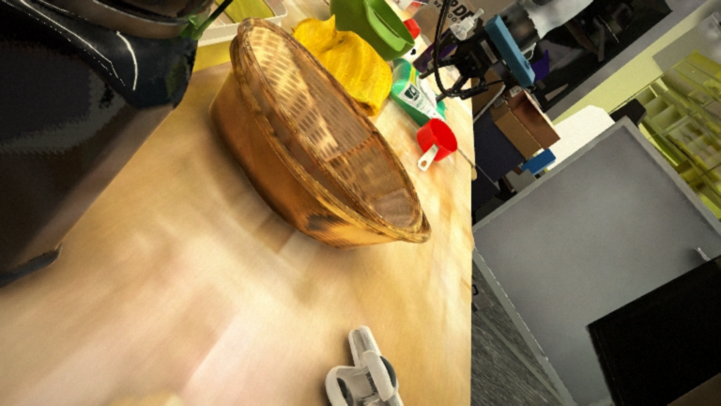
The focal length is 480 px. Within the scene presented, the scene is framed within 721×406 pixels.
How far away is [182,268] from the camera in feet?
0.972

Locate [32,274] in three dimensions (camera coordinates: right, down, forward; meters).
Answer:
(-0.156, 0.034, 0.228)

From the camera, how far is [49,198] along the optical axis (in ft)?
0.602

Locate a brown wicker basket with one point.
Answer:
(271, 74)

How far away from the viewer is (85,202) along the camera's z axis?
20.5 centimetres

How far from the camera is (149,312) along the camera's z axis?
26.1cm

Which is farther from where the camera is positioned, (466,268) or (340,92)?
(466,268)

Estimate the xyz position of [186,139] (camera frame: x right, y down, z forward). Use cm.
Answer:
(-13.7, -5.0, 37.6)

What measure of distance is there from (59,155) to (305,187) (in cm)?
18.7

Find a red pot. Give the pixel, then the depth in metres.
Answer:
(444, 146), 0.888 metres

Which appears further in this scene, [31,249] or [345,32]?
[345,32]

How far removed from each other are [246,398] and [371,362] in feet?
0.265

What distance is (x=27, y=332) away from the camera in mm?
211

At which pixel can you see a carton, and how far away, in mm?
(543, 130), 2688 mm

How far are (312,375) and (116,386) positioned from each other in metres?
0.130

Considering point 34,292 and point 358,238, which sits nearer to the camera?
point 34,292

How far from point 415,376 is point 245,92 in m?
0.271

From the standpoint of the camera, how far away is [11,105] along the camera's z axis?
0.151 meters

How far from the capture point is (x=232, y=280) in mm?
321

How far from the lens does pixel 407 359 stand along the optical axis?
41.7 cm
